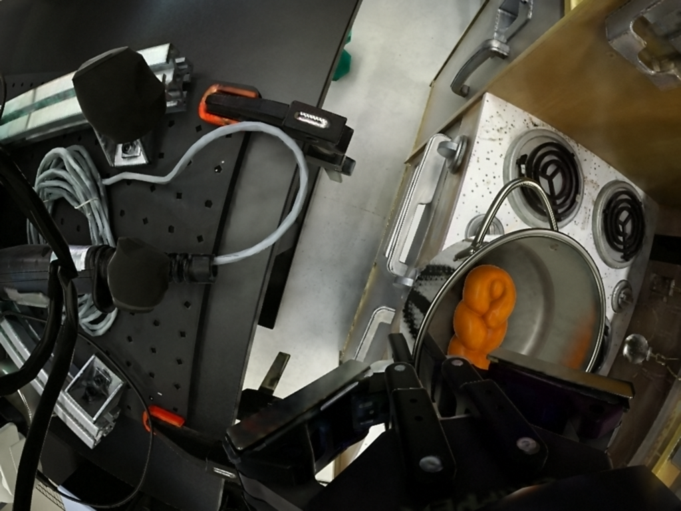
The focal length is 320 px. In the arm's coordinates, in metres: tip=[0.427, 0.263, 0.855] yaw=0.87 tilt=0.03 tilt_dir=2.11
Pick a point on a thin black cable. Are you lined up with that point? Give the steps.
Thin black cable: pixel (112, 361)
Where the gripper would land: (355, 242)
Gap right in the image ≈ -0.230 m
Gap up in the image ≈ -0.040 m
Image right, in the arm's axes = (cos(yaw), sin(yaw)) = (cos(0.87), sin(0.87)) = (0.645, 0.764)
Image up, in the arm's axes = (-sin(yaw), cos(yaw)) = (-0.764, 0.645)
Move = gap right × image right + gap up × image up = -0.230 × (0.645, 0.764) + (-0.040) × (-0.764, 0.645) = (-0.118, -0.202) m
Goal = tip + move = (0.427, 0.263) + (-0.118, -0.202) = (0.309, 0.061) m
Length of the move = √((-0.118)² + (-0.202)²) = 0.234 m
Lined up (within 0.02 m)? 0.234 ≥ 0.02, so no
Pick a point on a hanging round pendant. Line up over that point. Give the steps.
Hanging round pendant: pixel (626, 344)
Where the gripper would land: (355, 242)
Gap right in the image ≈ 0.371 m
Gap up in the image ≈ -0.106 m
Image right, in the arm's axes = (cos(yaw), sin(yaw)) = (cos(0.87), sin(0.87)) = (0.645, 0.764)
Image up, in the arm's axes = (-sin(yaw), cos(yaw)) = (-0.764, 0.645)
Move = gap right × image right + gap up × image up = 0.371 × (0.645, 0.764) + (-0.106) × (-0.764, 0.645) = (0.320, 0.215) m
Goal = tip + move = (0.427, 0.263) + (0.320, 0.215) = (0.747, 0.478) m
Length of the move = √(0.320² + 0.215²) = 0.386 m
Lined up already (within 0.02 m)? 0.386 ≥ 0.02, so no
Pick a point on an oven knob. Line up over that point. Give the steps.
Oven knob: pixel (451, 148)
Where the gripper would land: (355, 242)
Gap right in the image ≈ 0.109 m
Gap up in the image ≈ 0.159 m
Image right, in the arm's axes = (cos(yaw), sin(yaw)) = (cos(0.87), sin(0.87)) = (0.645, 0.764)
Image up, in the arm's axes = (-sin(yaw), cos(yaw)) = (-0.764, 0.645)
Move = gap right × image right + gap up × image up = 0.109 × (0.645, 0.764) + 0.159 × (-0.764, 0.645) = (-0.051, 0.186) m
Goal = tip + move = (0.427, 0.263) + (-0.051, 0.186) = (0.376, 0.449) m
Length of the move = √((-0.051)² + 0.186²) = 0.193 m
Lined up already (within 0.02 m)? 0.193 ≥ 0.02, so no
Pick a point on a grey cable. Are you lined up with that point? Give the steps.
Grey cable: pixel (80, 187)
Where the gripper would land: (355, 242)
Gap right in the image ≈ -0.234 m
Gap up in the image ≈ 0.104 m
Image right, in the arm's axes = (cos(yaw), sin(yaw)) = (cos(0.87), sin(0.87)) = (0.645, 0.764)
Image up, in the arm's axes = (-sin(yaw), cos(yaw)) = (-0.764, 0.645)
Move = gap right × image right + gap up × image up = -0.234 × (0.645, 0.764) + 0.104 × (-0.764, 0.645) = (-0.230, -0.112) m
Goal = tip + move = (0.427, 0.263) + (-0.230, -0.112) = (0.197, 0.151) m
Length of the move = √((-0.230)² + (-0.112)²) = 0.256 m
Lined up (within 0.02 m)? 0.256 ≥ 0.02, so no
